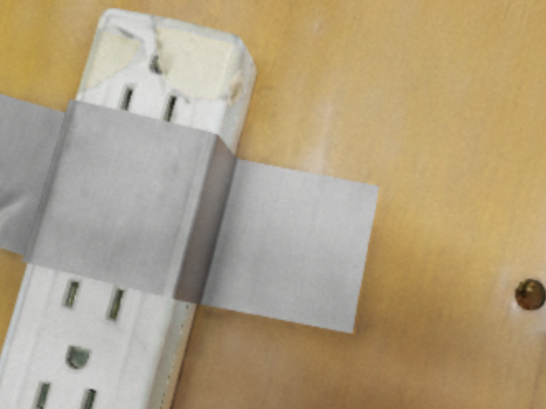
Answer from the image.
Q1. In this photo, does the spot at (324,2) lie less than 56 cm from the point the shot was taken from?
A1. yep

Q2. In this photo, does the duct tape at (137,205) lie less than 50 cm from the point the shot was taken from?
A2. yep

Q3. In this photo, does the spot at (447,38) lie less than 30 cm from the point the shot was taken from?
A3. yep

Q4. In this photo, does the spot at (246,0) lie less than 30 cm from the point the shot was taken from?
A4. yep

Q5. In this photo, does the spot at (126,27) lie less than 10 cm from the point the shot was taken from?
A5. nope

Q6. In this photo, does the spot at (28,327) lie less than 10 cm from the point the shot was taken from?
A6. nope

